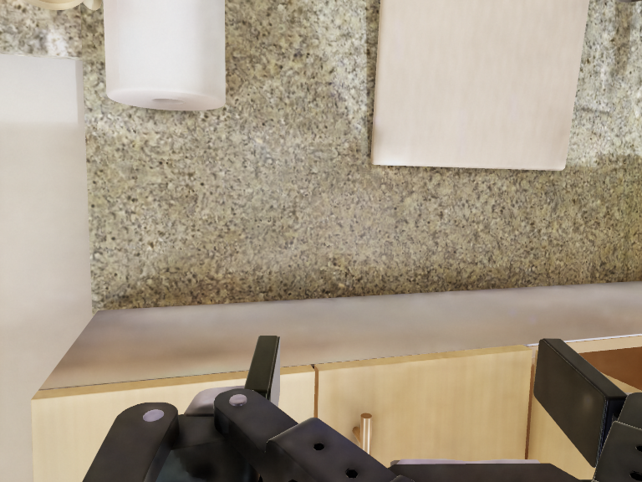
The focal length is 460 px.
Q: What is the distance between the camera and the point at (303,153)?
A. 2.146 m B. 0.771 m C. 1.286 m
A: B
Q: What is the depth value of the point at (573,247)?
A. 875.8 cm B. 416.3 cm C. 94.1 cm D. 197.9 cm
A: C
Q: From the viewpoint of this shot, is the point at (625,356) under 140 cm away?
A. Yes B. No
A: A
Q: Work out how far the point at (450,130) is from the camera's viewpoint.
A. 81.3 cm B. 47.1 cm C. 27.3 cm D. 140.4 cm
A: A
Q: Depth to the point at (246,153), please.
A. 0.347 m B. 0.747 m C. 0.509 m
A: B
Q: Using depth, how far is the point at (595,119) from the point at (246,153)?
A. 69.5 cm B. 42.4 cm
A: A
